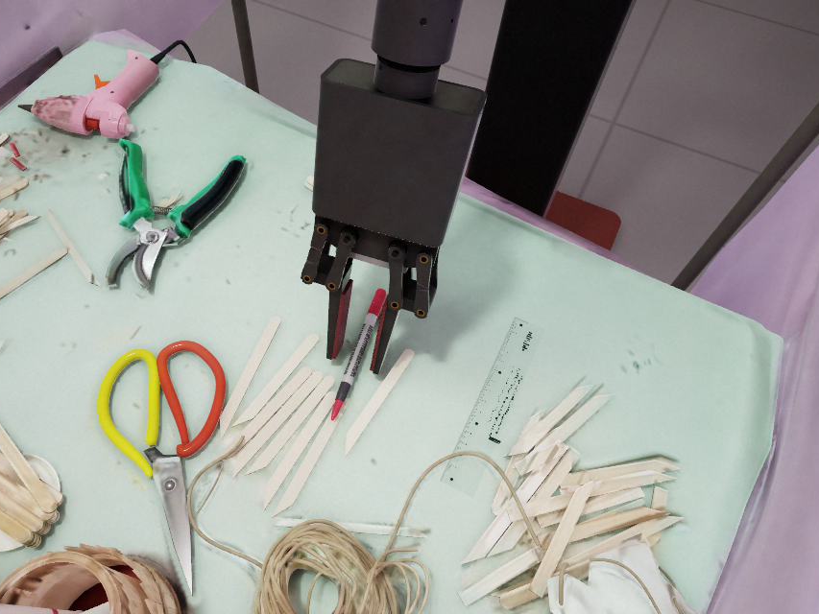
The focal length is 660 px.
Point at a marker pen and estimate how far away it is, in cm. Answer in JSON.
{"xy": [352, 366], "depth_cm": 53.6}
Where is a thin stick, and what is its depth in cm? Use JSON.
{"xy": [24, 279], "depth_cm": 59.2}
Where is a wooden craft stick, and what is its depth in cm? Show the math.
Location: (277, 481)
Endpoints: (265, 498), (334, 391)
Size in the image = sqrt((334 - 265)^2 + (498 - 391)^2) = 127 px
Actual size: about 10.0 cm
Depth = focal length * actual size / size in the image = 660 * 10.0 / 127 = 52.0 cm
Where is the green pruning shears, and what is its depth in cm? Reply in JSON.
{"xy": [134, 185], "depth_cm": 62.7}
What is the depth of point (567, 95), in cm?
96.2
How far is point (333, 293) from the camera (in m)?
0.492
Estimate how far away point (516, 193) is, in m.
1.173
